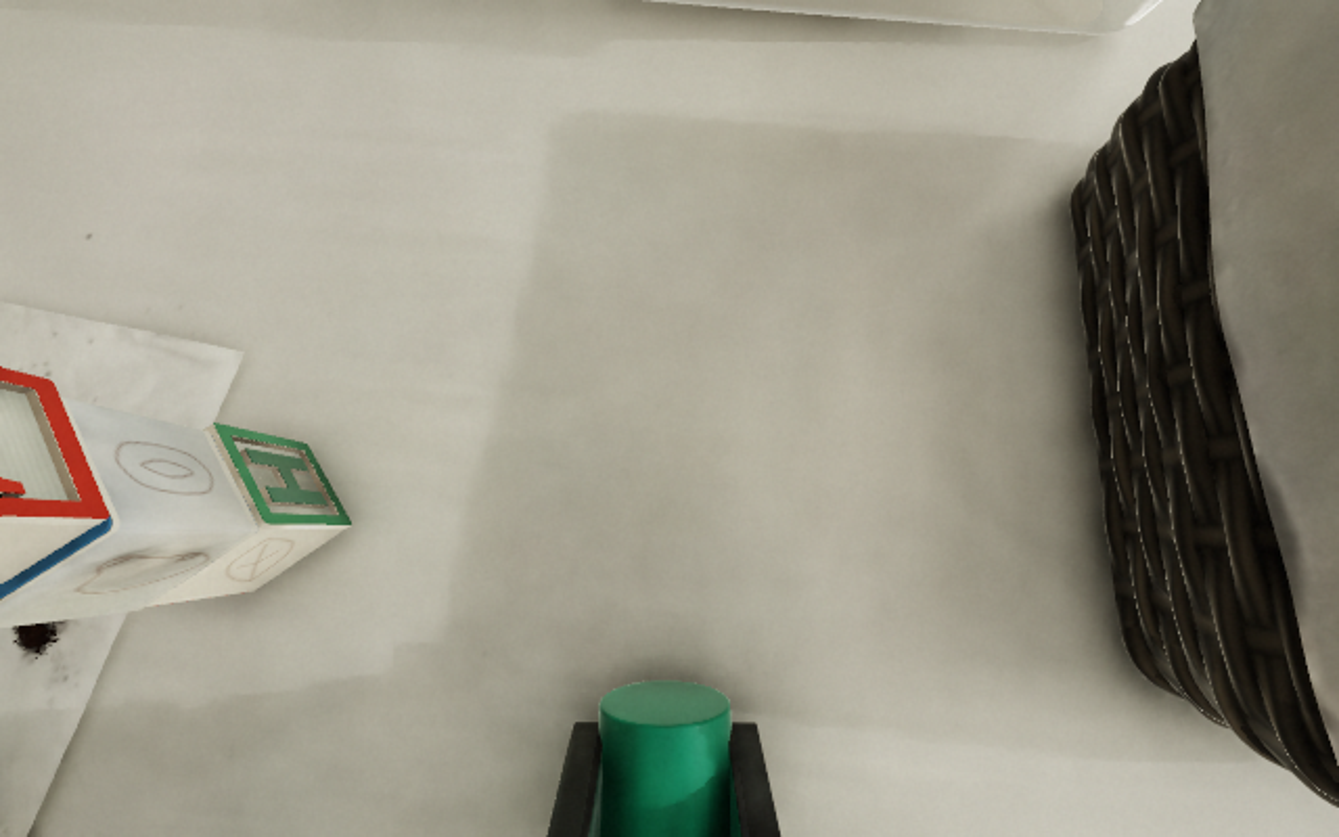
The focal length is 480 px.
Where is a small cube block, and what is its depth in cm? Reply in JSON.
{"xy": [275, 496], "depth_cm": 11.6}
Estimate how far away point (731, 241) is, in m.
0.157
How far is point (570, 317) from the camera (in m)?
0.151
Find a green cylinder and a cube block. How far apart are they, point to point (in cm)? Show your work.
Green cylinder: pixel (643, 798), depth ~ 8.8 cm
Cube block: pixel (160, 536), depth ~ 8.8 cm
Offset in the image plane ~ 10.0 cm
Depth offset = 8.8 - 8.8 = 0.0 cm
Straight-line distance = sqrt(offset in the image plane**2 + depth offset**2) = sqrt(10.0**2 + 0.0**2) = 10.0 cm
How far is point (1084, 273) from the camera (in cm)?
14.7
